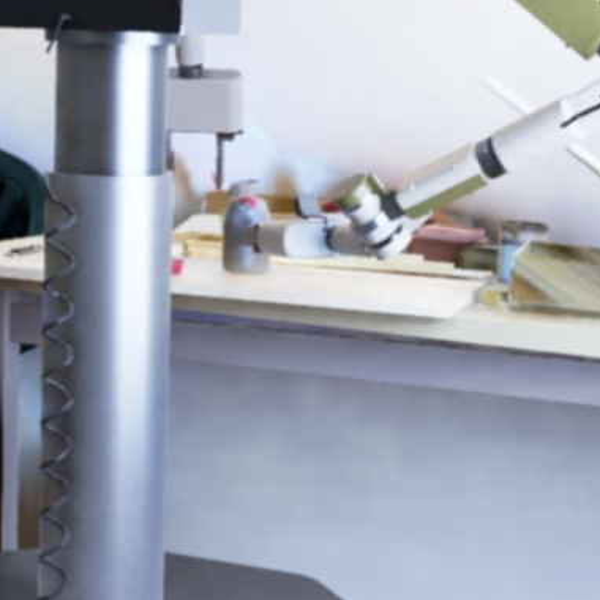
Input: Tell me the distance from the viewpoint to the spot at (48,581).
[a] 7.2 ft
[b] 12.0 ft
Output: a
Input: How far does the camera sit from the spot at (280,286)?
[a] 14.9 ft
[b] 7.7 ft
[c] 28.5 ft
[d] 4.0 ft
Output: b
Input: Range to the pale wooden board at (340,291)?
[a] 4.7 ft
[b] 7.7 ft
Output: b
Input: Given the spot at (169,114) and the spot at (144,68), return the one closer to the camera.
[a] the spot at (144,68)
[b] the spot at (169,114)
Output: a
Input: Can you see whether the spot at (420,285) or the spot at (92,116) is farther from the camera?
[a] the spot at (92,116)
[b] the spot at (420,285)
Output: b
